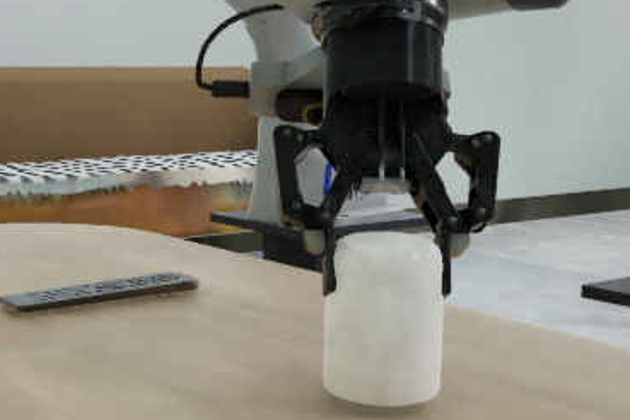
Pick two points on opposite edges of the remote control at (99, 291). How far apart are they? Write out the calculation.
Real span: about 18.6 cm
Edge pixels: (1, 305), (199, 278)
Span in the image = sqrt((199 - 1)^2 + (305 - 278)^2) = 200 px
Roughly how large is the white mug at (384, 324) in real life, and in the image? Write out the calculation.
Real span: about 10.5 cm
Edge pixels: (384, 232), (384, 406)
Span in the image = 406 - 232 = 174 px
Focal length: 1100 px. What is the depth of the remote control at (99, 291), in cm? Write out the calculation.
Distance from the camera = focal length * real span / span in the image = 1100 * 18.6 / 200 = 102.3 cm
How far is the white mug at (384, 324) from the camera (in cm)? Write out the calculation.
Distance from the camera = focal length * real span / span in the image = 1100 * 10.5 / 174 = 66.4 cm
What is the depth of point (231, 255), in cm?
120.6
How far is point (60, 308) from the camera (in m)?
0.937
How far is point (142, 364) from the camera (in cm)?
76.7
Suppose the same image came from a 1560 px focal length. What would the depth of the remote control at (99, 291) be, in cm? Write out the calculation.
Distance from the camera = focal length * real span / span in the image = 1560 * 18.6 / 200 = 145.1 cm
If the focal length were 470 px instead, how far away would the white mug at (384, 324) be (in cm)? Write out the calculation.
Distance from the camera = focal length * real span / span in the image = 470 * 10.5 / 174 = 28.4 cm
